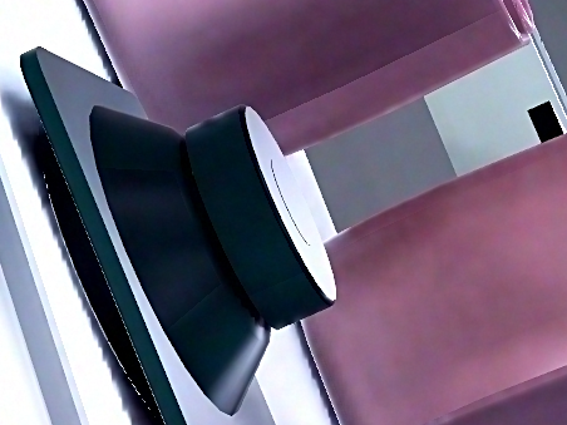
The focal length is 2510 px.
- depth at the black driver at (198, 286) (centimeters): 30.1
- depth at pixel (343, 275) (centimeters): 43.1
- depth at pixel (210, 354) (centimeters): 30.4
- depth at pixel (459, 360) (centimeters): 42.0
